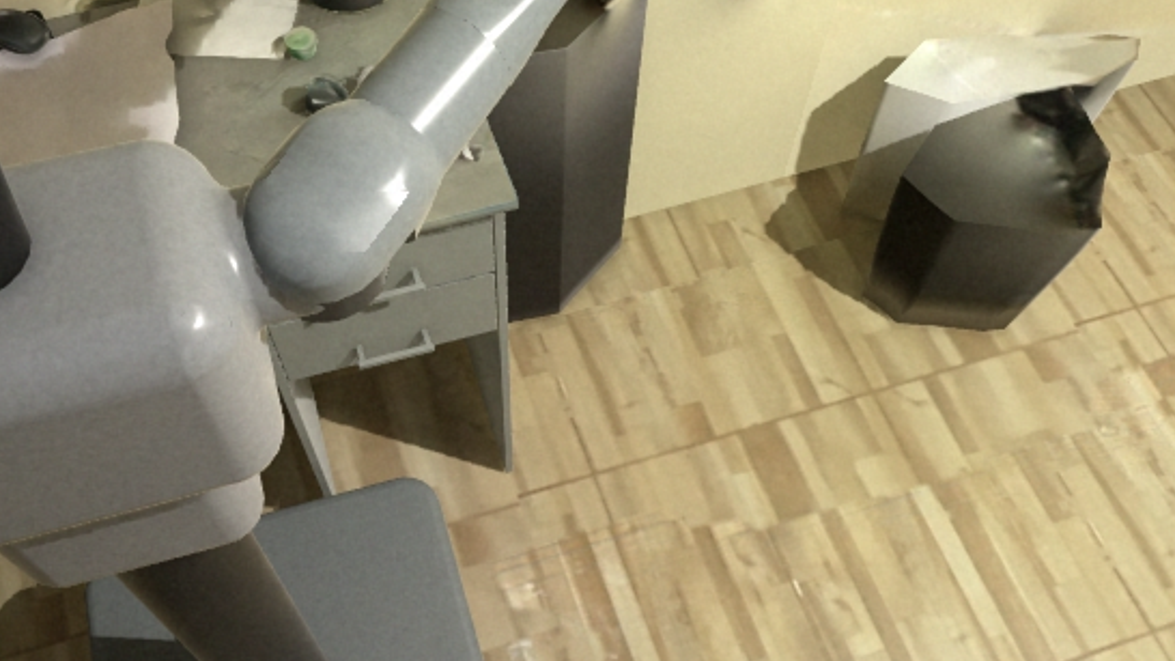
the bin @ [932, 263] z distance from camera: 214 centimeters.
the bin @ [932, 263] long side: 54 centimeters.
